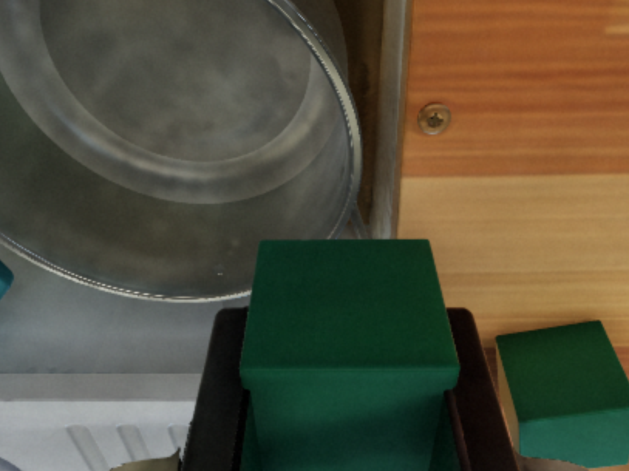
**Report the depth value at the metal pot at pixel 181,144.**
Depth: 9.1 inches.

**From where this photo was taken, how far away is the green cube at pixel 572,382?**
Around 5.6 inches.

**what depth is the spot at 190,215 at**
It's 9.2 inches away.

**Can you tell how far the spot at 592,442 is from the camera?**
About 5.6 inches from the camera.

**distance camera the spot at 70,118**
I'd say 8.8 inches.

